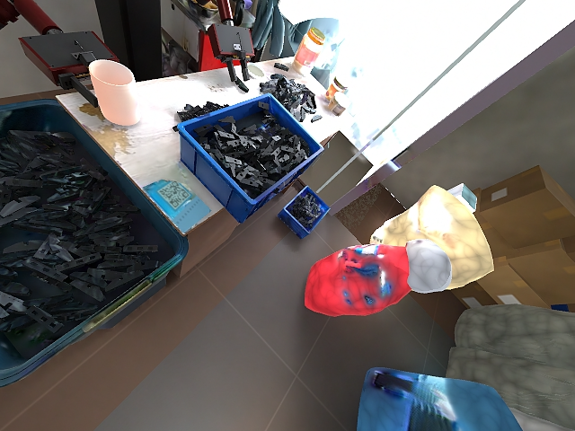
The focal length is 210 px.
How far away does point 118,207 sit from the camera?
515mm

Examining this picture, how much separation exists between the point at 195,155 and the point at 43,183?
0.333 metres

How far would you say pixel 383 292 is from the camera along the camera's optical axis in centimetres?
97.7

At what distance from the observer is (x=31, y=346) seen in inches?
16.27

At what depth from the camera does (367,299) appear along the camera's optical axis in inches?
40.76

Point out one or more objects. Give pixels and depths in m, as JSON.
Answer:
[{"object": "jar", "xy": [311, 51], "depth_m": 0.975}, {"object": "blue qr code card", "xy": [184, 215], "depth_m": 0.516}, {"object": "pale orange cup", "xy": [113, 104], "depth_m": 0.491}]

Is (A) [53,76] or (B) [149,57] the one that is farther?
(B) [149,57]

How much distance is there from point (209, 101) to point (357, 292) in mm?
1031

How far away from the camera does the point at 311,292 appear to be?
128.2 cm

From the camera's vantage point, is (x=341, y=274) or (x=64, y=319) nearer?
(x=64, y=319)

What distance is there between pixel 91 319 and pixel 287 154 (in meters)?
0.582

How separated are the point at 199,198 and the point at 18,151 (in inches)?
17.88

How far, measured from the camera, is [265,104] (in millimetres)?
658

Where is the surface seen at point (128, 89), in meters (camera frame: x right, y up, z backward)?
(-0.361, 0.286, -0.478)

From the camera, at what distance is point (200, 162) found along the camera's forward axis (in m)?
0.516

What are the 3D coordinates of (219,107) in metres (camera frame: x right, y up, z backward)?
(-0.225, 0.360, -0.708)

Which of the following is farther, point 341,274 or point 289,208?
point 289,208

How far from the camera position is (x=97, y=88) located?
1.519 ft
